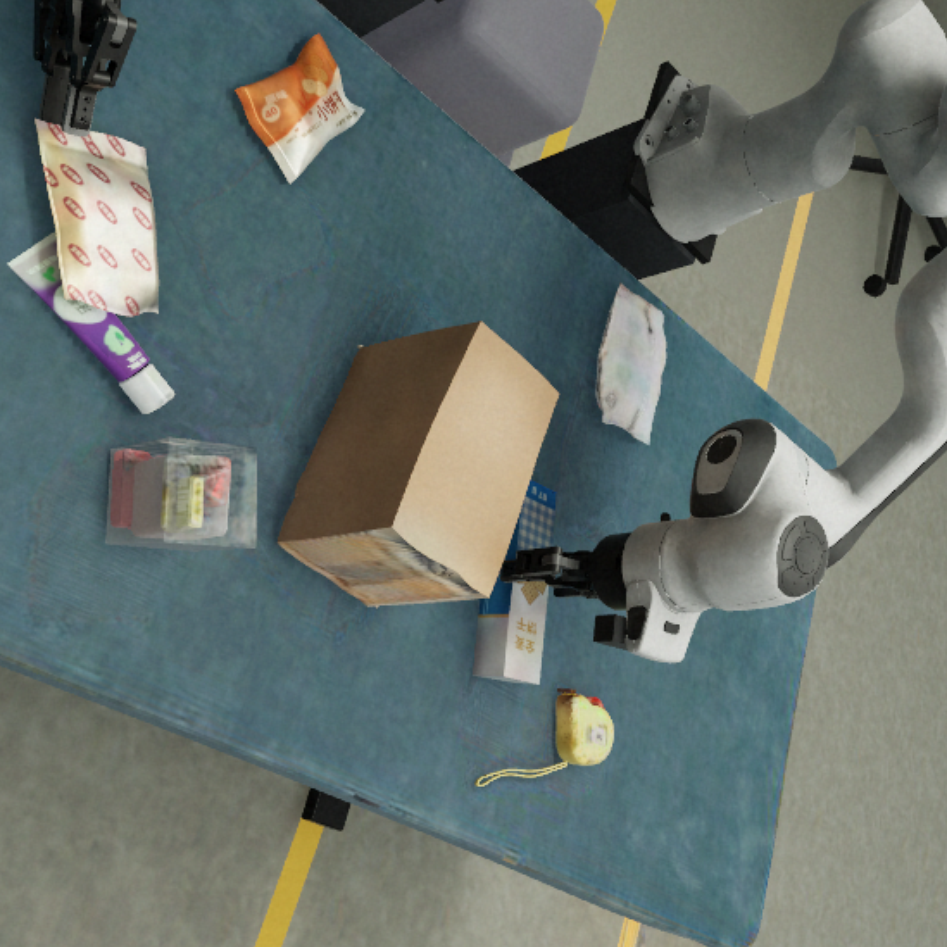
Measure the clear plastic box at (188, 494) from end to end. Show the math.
True size: about 12.7 cm
Edges: (108, 490), (256, 498)
Apparent size = sqrt((256 - 108)^2 + (498 - 490)^2) = 148 px
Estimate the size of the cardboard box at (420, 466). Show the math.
True size: about 29.0 cm
Edges: (368, 606), (475, 322)
Apparent size = sqrt((475 - 368)^2 + (606 - 322)^2) = 303 px
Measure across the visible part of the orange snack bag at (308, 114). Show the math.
True size: about 7.9 cm
Edges: (279, 70), (327, 142)
Apparent size = sqrt((327 - 279)^2 + (142 - 70)^2) = 87 px
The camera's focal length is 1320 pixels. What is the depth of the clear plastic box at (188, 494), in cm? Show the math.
Depth = focal length * true size / apparent size = 1320 * 12.7 / 148 = 113.3 cm
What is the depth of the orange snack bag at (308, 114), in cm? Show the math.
Depth = focal length * true size / apparent size = 1320 * 7.9 / 87 = 119.9 cm
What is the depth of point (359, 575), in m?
1.22
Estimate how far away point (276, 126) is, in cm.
124.9
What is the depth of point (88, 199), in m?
1.09
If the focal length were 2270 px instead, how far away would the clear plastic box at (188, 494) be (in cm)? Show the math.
Depth = focal length * true size / apparent size = 2270 * 12.7 / 148 = 194.8 cm
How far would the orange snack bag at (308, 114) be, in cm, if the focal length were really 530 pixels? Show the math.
Depth = focal length * true size / apparent size = 530 * 7.9 / 87 = 48.1 cm
